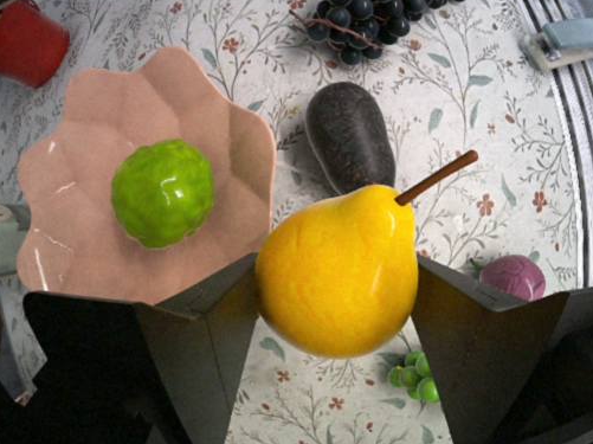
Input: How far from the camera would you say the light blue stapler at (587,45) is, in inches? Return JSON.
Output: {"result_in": 7.1}
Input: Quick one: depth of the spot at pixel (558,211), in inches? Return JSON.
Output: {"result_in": 8.6}
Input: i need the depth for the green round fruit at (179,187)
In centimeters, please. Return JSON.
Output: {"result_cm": 17.6}
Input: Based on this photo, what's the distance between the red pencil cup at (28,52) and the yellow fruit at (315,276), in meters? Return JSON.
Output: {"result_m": 0.391}
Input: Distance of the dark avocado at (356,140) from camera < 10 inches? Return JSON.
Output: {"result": true}
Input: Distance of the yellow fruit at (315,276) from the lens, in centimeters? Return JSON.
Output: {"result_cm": 7.7}
